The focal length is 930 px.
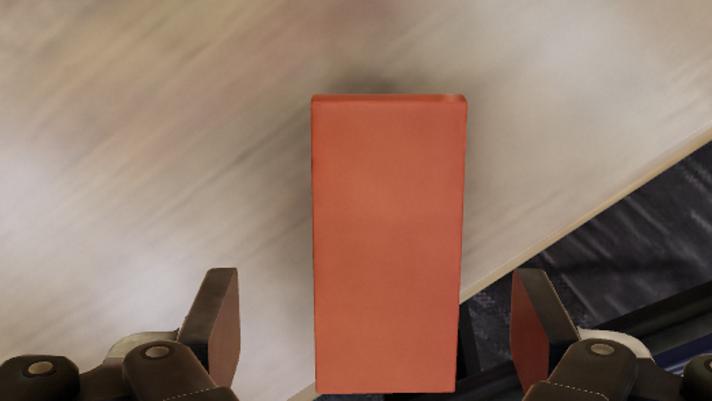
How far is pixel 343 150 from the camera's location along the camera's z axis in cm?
21.7

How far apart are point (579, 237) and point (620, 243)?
6.0cm

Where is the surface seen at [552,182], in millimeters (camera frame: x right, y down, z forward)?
(55, -5, 261)

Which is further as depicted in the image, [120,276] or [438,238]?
[120,276]

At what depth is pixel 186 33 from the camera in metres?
0.245

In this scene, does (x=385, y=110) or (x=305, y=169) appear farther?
(x=305, y=169)

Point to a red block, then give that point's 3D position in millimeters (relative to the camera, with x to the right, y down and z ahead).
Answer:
(363,211), at (2, 3, 223)

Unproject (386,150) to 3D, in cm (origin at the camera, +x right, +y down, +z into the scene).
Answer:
(0.7, -1.2, 21.7)

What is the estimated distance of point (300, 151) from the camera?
0.258 metres

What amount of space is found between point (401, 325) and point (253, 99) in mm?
73

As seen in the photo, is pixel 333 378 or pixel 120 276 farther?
pixel 120 276

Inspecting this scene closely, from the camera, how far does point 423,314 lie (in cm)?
23.4

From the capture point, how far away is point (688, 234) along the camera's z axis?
4.344 ft

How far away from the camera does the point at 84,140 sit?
10.13 inches

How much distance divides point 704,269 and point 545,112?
1.189m

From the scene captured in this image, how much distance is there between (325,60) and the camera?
0.813 feet

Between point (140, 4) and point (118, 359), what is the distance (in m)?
0.111

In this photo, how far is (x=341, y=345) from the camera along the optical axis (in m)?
0.237
